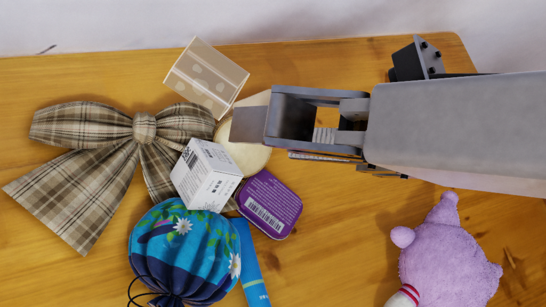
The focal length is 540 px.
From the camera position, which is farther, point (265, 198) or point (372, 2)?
point (372, 2)

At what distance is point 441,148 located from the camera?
23.1 centimetres

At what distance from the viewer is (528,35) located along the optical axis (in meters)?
0.84

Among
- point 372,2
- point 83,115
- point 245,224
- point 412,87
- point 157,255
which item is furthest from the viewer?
point 372,2

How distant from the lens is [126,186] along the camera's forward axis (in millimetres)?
406

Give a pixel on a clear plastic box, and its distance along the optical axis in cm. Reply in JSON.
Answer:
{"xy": [193, 75], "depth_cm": 44.5}

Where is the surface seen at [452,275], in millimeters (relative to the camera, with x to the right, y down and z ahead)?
(154, 104, 459)

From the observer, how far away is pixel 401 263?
0.47 metres

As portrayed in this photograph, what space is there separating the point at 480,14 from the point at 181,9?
0.42 m

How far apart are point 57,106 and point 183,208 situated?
0.12 m

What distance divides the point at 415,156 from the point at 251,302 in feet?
0.71

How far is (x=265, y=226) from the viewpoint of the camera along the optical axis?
0.44 metres

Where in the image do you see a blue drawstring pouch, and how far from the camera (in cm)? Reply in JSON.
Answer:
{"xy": [203, 247], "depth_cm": 38.4}

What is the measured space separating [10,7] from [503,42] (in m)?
0.71

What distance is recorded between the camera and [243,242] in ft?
1.41

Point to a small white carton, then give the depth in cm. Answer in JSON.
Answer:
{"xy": [195, 180], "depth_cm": 39.3}

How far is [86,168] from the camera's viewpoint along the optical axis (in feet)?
1.30

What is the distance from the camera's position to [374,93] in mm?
261

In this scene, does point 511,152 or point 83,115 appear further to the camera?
point 83,115

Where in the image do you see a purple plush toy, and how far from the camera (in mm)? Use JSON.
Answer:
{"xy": [449, 251], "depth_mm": 467}

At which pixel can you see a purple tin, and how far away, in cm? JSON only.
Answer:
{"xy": [273, 195], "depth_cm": 45.2}

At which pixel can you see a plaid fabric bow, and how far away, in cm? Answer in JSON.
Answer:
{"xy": [61, 187], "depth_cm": 38.4}

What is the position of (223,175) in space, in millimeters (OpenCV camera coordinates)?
(-36, 16, 390)
